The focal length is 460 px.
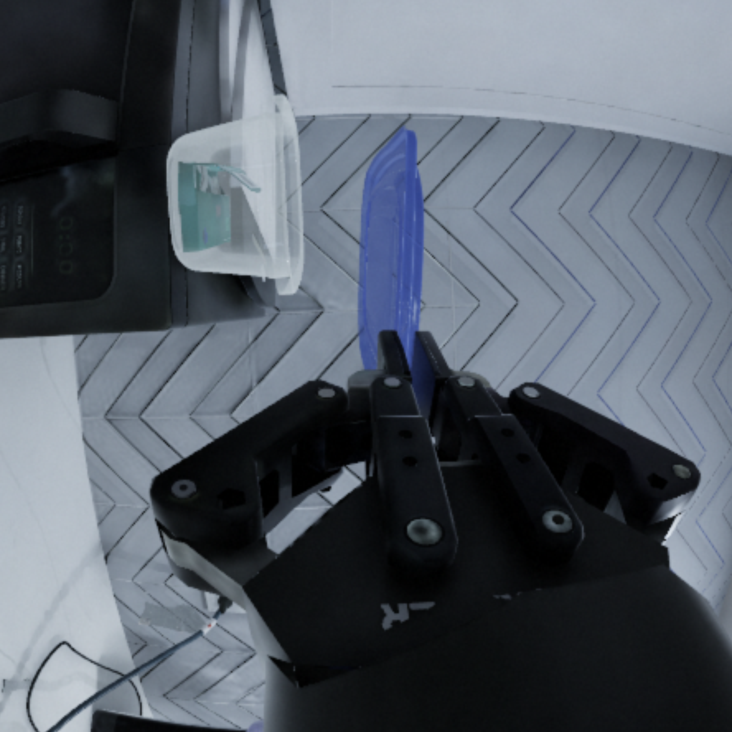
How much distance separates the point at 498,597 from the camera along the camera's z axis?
6.7 cm

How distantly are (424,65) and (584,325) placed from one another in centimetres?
46.6

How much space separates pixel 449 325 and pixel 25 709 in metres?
0.81

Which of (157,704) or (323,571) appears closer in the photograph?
(323,571)

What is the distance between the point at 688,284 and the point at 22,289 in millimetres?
949

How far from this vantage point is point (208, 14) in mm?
263

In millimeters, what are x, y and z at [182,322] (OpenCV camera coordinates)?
(-104, -24, 244)

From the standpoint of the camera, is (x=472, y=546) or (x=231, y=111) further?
(x=231, y=111)

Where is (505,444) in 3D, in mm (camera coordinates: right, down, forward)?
(30, 17, 95)

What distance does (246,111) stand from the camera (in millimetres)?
341

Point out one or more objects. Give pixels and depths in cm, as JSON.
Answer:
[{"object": "dark cable", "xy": [60, 722], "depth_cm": 33.2}, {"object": "clear plastic container", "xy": [243, 195], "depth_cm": 20.6}, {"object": "blue plastic lid", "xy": [389, 241], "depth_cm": 18.6}, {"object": "black microwave", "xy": [55, 200], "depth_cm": 21.2}]

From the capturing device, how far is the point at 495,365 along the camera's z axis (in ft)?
2.24

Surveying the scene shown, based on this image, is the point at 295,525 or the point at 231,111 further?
the point at 295,525

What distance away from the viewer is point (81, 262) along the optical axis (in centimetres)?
21.9

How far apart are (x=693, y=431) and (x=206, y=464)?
93.5 centimetres

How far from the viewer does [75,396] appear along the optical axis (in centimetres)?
62.4

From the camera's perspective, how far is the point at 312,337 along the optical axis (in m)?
0.66

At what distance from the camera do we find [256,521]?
0.263 feet
